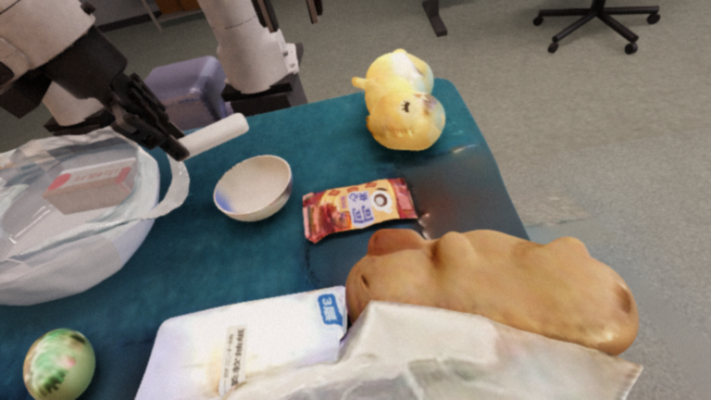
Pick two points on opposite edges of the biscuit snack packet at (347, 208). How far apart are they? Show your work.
Real span ~ 16.0 cm
Edge pixels: (303, 219), (409, 194)
Span in pixels = sqrt((409 - 303)**2 + (219 - 194)**2) = 109 px
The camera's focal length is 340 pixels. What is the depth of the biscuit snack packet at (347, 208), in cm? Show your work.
Distance = focal length * real span / span in pixels = 340 * 16.0 / 109 = 49.9 cm
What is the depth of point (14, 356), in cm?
45.6
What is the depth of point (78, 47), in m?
0.353
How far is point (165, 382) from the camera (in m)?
0.328
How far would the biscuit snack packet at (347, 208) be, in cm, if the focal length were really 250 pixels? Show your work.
Distance = focal length * real span / span in pixels = 250 * 16.0 / 109 = 36.7 cm
